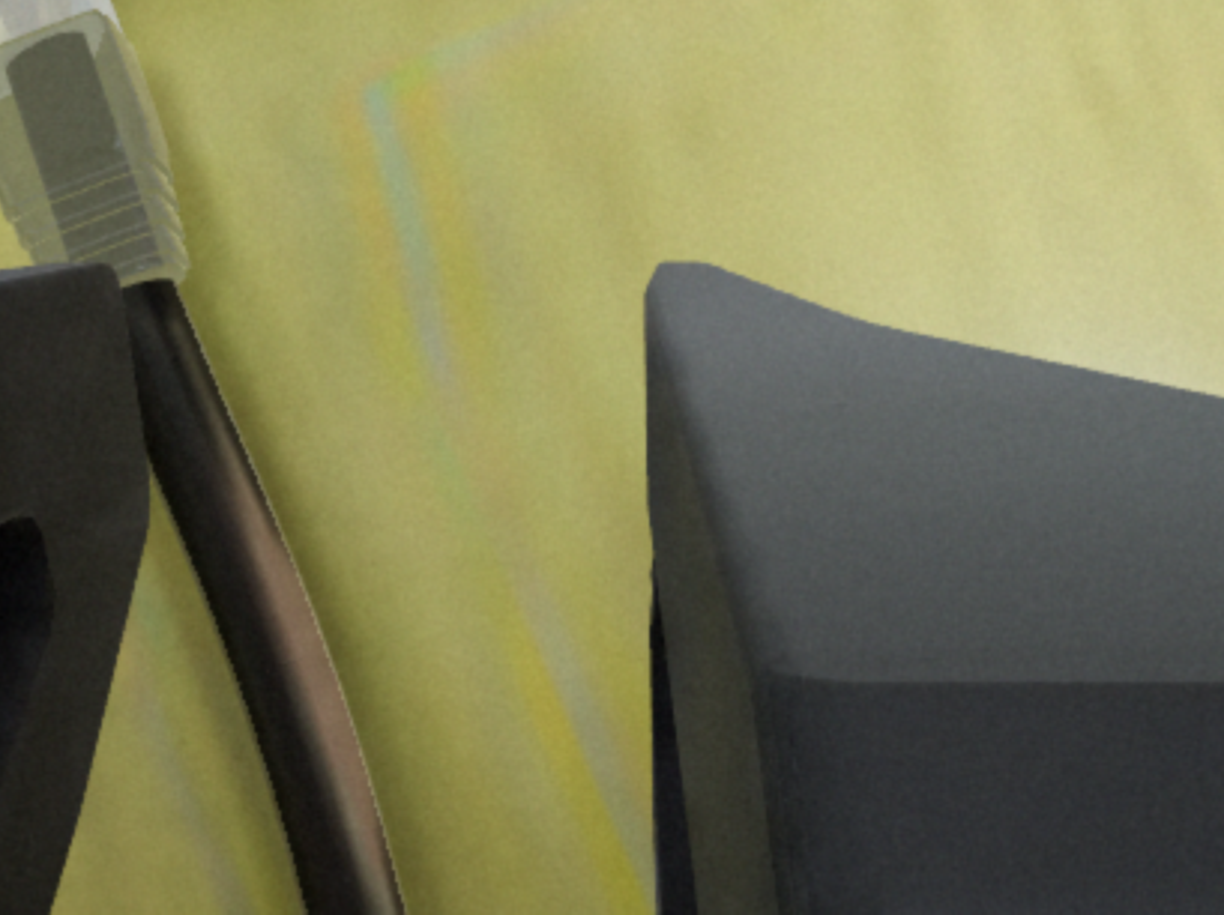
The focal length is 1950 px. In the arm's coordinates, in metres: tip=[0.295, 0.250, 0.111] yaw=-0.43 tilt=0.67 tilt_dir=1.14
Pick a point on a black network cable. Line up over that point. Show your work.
Black network cable: at (243, 542)
Spot straight below the gripper: (506, 506)
Offset right in the image ~ -0.017 m
Offset up in the image ~ -0.004 m
Image right, in the arm's axes = (cos(yaw), sin(yaw)) = (cos(-0.43), sin(-0.43)) = (0.909, -0.417)
Image up, in the arm's axes = (-sin(yaw), cos(yaw)) = (0.417, 0.909)
Move = offset right * image right + offset up * image up = -0.017 * (0.909, -0.417) + (-0.004) * (0.417, 0.909) = (-0.017, 0.003) m
Goal = tip + move = (0.295, 0.250) + (-0.017, 0.003) = (0.278, 0.253) m
Distance to move = sqrt((-0.017)**2 + 0.003**2) = 0.017 m
Lined up to begin with (within 0.02 m)? 0.017 < 0.02, so yes
